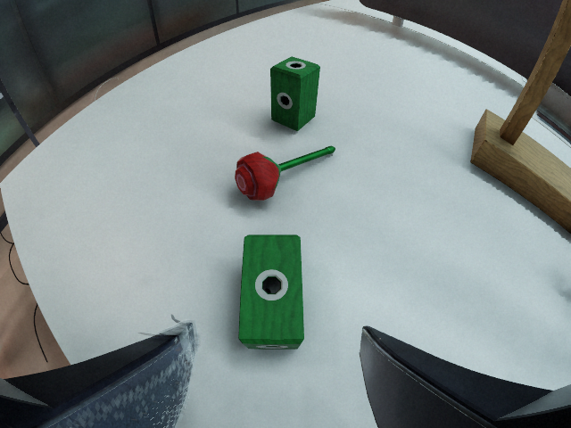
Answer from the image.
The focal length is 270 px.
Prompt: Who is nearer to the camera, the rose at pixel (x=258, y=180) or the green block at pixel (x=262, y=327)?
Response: the green block

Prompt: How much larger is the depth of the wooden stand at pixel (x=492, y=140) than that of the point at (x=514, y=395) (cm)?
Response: approx. 16.0 centimetres

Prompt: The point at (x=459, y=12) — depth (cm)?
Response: approx. 33.8 centimetres

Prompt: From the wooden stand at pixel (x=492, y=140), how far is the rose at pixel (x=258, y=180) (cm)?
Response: approx. 20.5 centimetres

